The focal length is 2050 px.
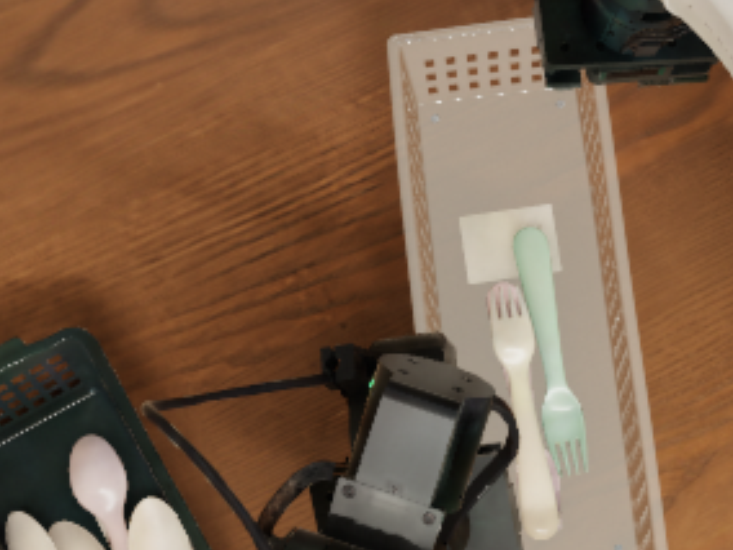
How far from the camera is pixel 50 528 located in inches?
49.59

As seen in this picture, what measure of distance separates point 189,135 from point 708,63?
0.353 m

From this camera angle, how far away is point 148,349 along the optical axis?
1.290 metres

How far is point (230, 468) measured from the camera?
1.264m

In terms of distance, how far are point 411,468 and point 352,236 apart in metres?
0.391

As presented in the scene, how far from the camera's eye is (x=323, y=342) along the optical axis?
50.42 inches

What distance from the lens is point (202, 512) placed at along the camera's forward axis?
1.259 m

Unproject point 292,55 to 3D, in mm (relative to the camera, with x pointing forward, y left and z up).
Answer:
(1334, 48, 142)

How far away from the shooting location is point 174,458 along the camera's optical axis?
126.9cm

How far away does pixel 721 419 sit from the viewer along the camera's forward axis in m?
1.245

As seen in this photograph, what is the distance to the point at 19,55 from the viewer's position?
4.434ft

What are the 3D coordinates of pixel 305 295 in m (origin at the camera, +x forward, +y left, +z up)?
(1.290, 0.038, -0.013)
